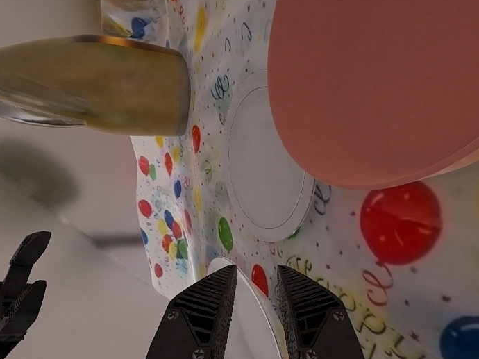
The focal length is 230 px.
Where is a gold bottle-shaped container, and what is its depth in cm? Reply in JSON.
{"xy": [103, 97], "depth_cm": 30.7}
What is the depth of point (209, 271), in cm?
32.5
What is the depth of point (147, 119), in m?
0.350
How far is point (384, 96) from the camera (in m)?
0.123
